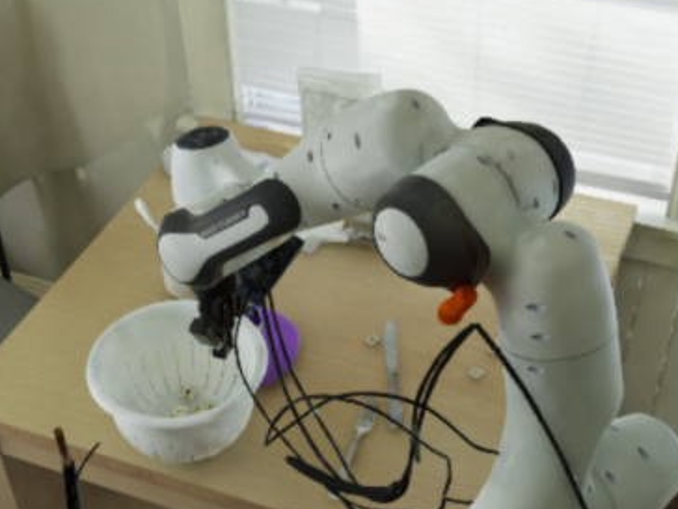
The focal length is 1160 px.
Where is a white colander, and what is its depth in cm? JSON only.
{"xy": [133, 424], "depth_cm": 158.9}
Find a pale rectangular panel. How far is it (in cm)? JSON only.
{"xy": [351, 79], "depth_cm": 215.8}
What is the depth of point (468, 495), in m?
1.674
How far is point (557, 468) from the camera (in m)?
1.098
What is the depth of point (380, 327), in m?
1.938
